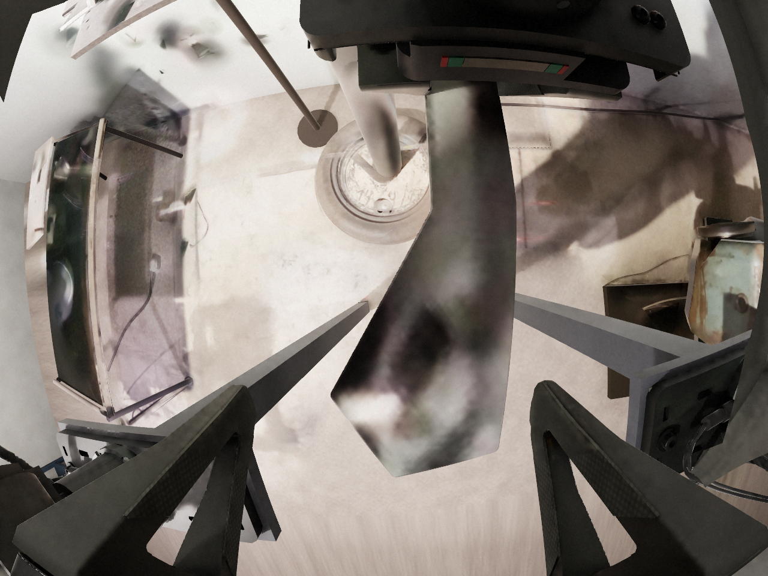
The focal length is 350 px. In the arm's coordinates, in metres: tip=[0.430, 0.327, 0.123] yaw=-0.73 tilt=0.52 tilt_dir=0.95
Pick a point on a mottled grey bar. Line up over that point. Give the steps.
Mottled grey bar: pixel (399, 369)
Spot straight below the gripper: (398, 358)
Error right in the picture ≈ 0.000 m
Error up in the picture ≈ -0.005 m
Picture right, in the arm's axes = (cos(yaw), sin(yaw)) = (cos(-0.73), sin(-0.73)) = (0.745, -0.667)
Picture up, in the arm's axes = (-sin(yaw), cos(yaw)) = (0.667, 0.745)
Move = error right × picture right + error up × picture up = 0.000 × (0.745, -0.667) + (-0.005) × (0.667, 0.745) = (-0.003, -0.004) m
Goal = tip + move = (0.430, 0.327) + (-0.003, -0.004) = (0.427, 0.323) m
Distance to move = √((-0.003)² + (-0.004)²) = 0.005 m
Lined up before moving (within 0.02 m)? 0.005 < 0.02, so yes
